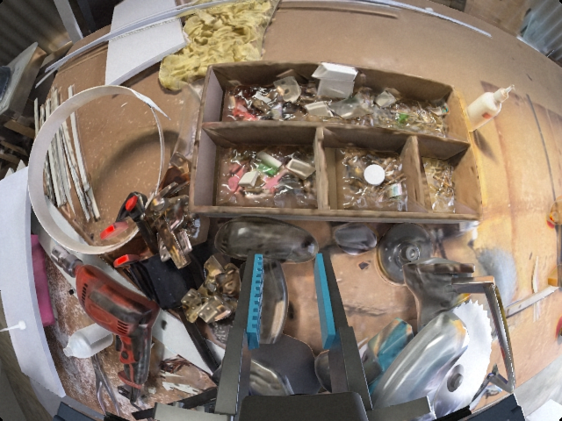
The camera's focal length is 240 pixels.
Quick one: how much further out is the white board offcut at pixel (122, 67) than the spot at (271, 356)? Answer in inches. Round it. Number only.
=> 5
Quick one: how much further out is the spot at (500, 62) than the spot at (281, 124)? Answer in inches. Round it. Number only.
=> 3
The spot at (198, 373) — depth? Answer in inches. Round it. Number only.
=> 12
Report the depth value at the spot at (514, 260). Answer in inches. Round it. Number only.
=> 12
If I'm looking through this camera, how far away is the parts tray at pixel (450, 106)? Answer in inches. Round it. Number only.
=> 11
